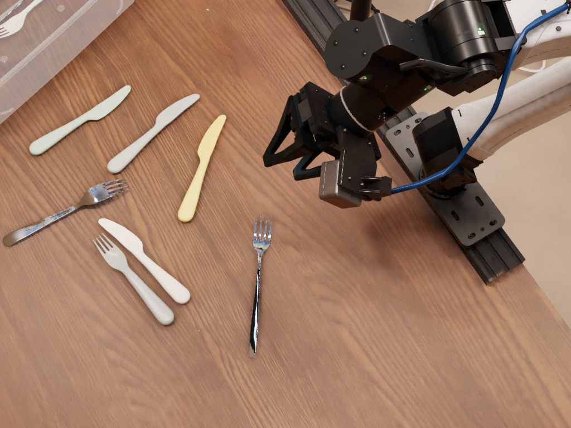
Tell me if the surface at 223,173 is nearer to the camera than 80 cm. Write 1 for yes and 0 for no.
0
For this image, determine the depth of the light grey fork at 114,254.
Roughly 116.8 cm
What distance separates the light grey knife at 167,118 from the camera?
Roughly 123.4 cm
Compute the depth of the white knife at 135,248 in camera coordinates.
Roughly 116.6 cm
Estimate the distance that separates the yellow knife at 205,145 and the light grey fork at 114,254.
Roughly 20.3 cm
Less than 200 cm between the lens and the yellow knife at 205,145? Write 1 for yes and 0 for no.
1
